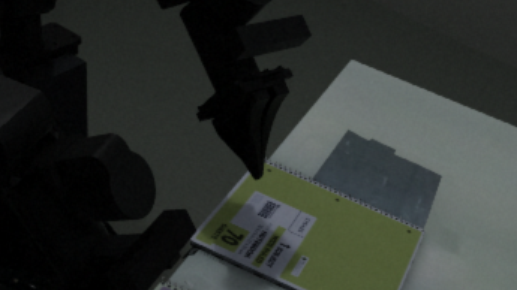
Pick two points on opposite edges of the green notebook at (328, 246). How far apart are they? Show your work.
Actual size: about 26.0 cm
Endpoints: (223, 200), (404, 280)
Apparent size = sqrt((404 - 223)^2 + (280 - 200)^2) = 198 px
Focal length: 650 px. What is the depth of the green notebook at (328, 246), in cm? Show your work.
Distance from the camera = focal length * actual size / apparent size = 650 * 26.0 / 198 = 85.4 cm
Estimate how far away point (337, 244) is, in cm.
85.7
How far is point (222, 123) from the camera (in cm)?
76.5
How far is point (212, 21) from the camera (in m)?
0.726
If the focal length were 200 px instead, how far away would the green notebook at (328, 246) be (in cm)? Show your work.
Distance from the camera = focal length * actual size / apparent size = 200 * 26.0 / 198 = 26.3 cm
